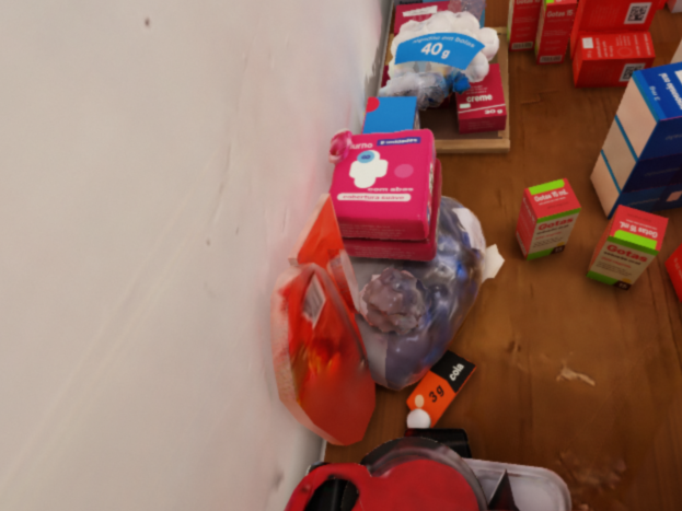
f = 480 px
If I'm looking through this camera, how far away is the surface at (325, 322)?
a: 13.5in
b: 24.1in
a
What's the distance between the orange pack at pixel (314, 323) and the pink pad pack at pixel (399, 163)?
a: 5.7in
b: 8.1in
a
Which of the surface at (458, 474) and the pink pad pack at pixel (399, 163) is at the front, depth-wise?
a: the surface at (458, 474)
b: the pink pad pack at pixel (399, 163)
a
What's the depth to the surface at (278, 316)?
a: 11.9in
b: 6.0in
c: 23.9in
a
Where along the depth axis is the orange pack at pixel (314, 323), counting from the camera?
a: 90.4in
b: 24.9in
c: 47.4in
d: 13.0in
d
